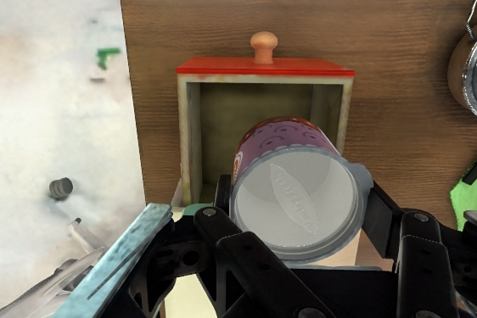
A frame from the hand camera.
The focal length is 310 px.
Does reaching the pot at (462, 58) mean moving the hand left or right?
right
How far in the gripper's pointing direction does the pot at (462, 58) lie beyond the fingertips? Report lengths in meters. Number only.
0.131
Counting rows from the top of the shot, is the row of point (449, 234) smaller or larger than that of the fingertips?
larger
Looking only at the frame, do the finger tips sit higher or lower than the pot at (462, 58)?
lower
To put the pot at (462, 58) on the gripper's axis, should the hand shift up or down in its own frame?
up
